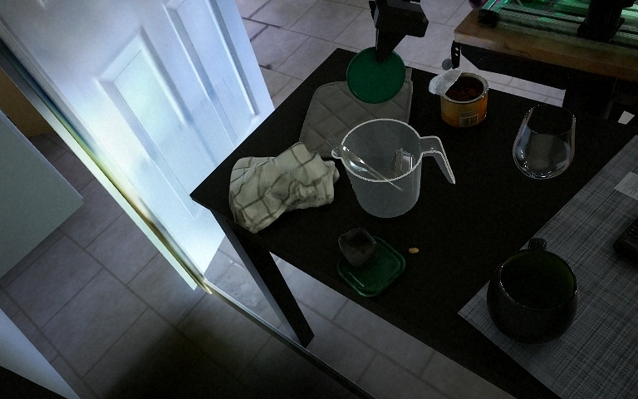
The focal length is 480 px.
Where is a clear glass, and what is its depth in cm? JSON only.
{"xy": [537, 134], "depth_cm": 71.8}
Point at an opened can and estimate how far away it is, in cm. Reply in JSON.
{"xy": [473, 114], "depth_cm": 87.7}
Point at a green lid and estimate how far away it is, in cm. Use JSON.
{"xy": [361, 79], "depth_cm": 72.0}
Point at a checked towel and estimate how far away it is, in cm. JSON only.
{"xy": [284, 188], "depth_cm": 85.1}
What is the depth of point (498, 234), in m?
0.75
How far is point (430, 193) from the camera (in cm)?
82.8
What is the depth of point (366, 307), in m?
0.81
